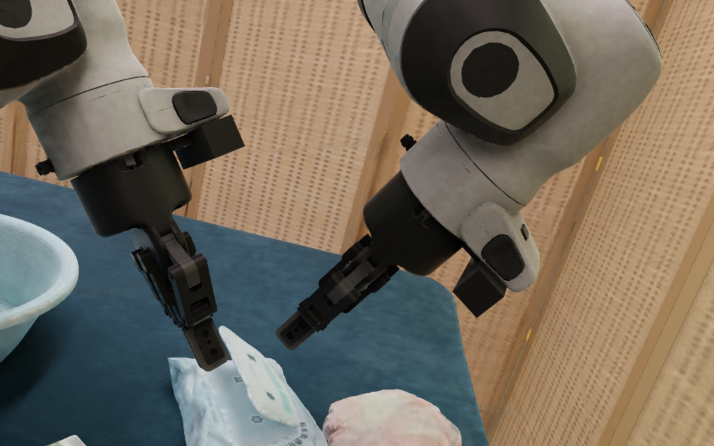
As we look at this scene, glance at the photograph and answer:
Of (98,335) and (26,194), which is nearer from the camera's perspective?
(98,335)

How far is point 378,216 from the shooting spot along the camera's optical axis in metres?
0.461

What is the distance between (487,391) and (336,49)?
92.0cm

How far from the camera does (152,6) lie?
150.6cm

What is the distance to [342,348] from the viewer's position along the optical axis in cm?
78.3

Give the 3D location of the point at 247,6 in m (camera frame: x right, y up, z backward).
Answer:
(-0.249, 0.491, -1.429)

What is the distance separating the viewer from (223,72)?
58.91 inches

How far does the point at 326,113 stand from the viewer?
4.424ft

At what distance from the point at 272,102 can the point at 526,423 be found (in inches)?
36.57

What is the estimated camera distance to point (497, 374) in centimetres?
158.6

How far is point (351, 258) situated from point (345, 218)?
34.30 inches

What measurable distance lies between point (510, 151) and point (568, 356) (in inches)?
39.61

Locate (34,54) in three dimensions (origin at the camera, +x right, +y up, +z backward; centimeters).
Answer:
(-18.4, 9.6, -35.9)

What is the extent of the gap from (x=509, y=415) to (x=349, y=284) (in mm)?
1239

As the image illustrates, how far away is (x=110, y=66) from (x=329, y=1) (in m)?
0.956

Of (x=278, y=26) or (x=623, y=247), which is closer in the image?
(x=623, y=247)

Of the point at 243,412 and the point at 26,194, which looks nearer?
the point at 243,412

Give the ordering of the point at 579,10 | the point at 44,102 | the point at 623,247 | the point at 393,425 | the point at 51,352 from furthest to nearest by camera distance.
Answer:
the point at 623,247 → the point at 51,352 → the point at 393,425 → the point at 44,102 → the point at 579,10

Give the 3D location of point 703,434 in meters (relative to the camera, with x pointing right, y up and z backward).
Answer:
(0.481, -0.294, -0.876)

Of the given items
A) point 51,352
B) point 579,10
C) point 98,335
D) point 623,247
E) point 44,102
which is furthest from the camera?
point 623,247

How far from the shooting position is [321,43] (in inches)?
52.46

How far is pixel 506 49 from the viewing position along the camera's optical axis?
34.4 centimetres

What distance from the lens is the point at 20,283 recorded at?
681mm
